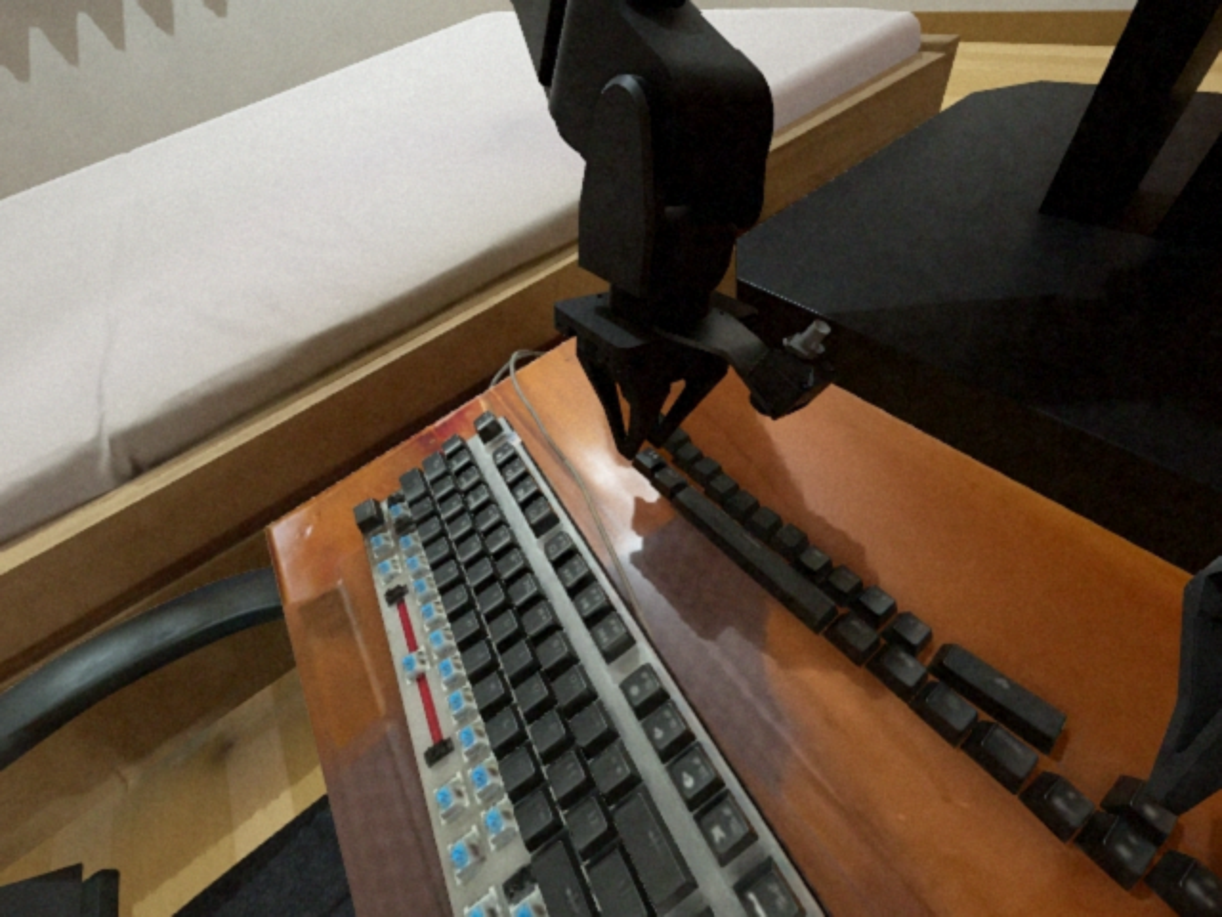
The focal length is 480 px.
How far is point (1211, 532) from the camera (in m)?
0.31
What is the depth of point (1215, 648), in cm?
14.7
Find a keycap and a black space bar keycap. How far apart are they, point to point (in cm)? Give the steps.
Keycap: pixel (1051, 799), depth ~ 19.4 cm
Black space bar keycap: pixel (737, 545), depth ~ 29.0 cm
Difference in the image plane ~ 13.3 cm
Depth difference = 29.0 - 19.4 = 9.6 cm
Total distance = sqrt(difference in the image plane**2 + depth difference**2) = sqrt(13.3**2 + 9.6**2) = 16.4 cm
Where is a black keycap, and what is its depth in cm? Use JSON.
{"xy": [890, 656], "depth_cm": 23.8}
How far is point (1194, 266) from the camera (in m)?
0.41
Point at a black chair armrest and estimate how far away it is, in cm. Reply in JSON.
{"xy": [20, 711], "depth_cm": 32.9}
